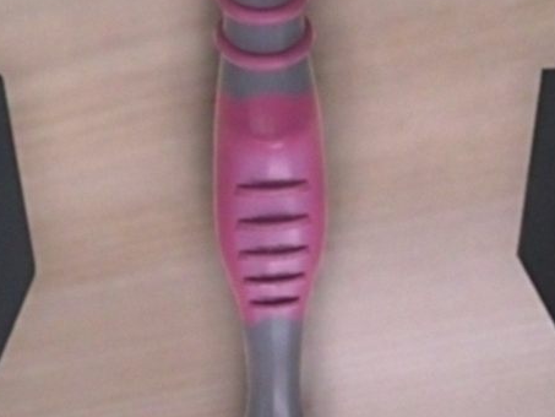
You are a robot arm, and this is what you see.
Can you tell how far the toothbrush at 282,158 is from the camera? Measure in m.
I'd estimate 0.087 metres.
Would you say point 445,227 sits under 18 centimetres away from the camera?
Yep.
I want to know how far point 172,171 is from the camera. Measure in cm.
Point 172,171 sits about 10.5 centimetres away.
